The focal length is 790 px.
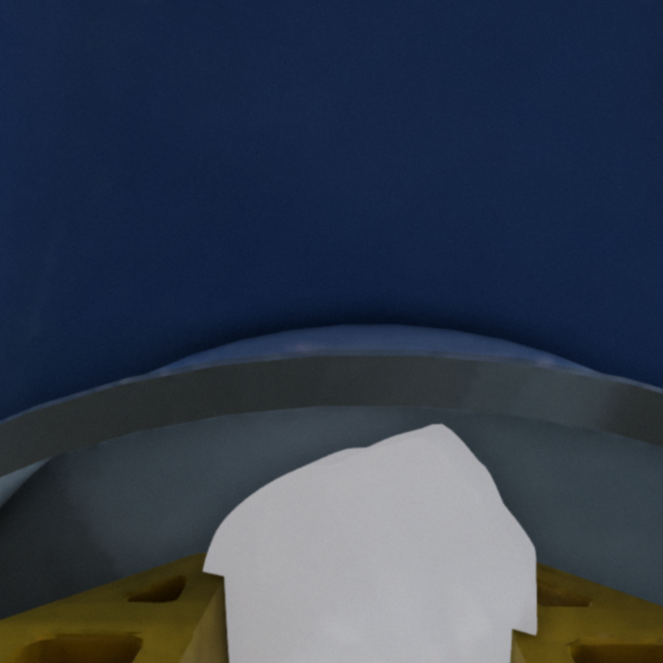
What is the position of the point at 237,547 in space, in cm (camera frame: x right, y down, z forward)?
(-1.0, 2.3, 8.2)

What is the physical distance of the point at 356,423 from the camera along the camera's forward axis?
0.116 metres

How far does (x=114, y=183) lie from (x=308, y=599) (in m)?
0.067

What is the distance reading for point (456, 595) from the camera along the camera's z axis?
0.073 m

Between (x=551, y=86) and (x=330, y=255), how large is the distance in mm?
39

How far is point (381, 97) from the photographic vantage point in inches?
4.33

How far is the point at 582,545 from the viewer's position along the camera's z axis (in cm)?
11.9

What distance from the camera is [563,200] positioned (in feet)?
0.369

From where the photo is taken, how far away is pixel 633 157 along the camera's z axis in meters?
0.111

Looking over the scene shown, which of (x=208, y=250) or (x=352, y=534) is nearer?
(x=352, y=534)

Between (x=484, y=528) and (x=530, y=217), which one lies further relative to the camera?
(x=530, y=217)

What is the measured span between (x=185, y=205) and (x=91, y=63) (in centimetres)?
2.4

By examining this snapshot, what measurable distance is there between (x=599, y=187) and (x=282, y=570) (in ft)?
0.228

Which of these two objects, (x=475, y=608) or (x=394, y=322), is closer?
(x=475, y=608)

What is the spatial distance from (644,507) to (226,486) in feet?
0.204

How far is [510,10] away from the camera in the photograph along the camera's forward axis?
0.349 ft

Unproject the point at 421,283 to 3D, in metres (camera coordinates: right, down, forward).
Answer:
(0.013, -0.007, 0.116)

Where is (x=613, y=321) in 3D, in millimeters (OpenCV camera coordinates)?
(41, -1, 116)

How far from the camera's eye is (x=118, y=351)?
0.121 metres

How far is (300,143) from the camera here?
11.2 cm
